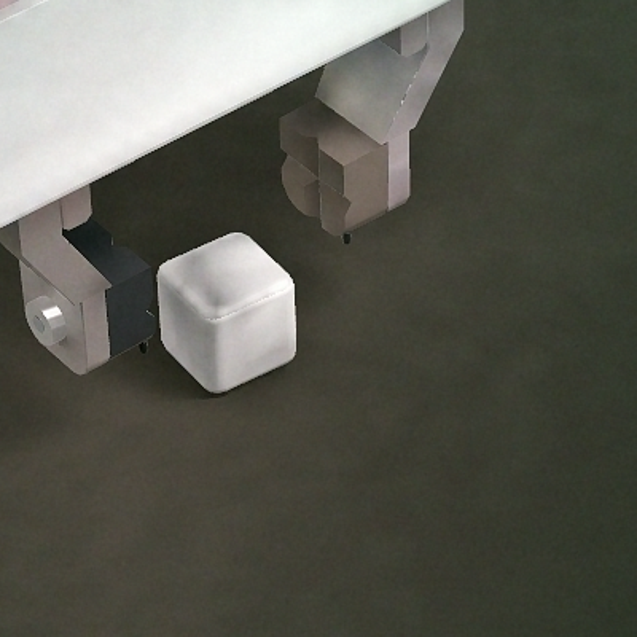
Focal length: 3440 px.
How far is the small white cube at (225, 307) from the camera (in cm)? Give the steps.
Real size ~ 2.4 cm
Endpoints: (199, 247), (256, 377)
Apparent size = sqrt((256 - 199)**2 + (377 - 247)**2) = 142 px
Distance from the camera = focal length * real size / apparent size = 3440 * 2.4 / 142 = 58.1 cm
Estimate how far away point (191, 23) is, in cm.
52.6
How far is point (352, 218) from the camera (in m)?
0.589
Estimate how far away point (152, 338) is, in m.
0.604
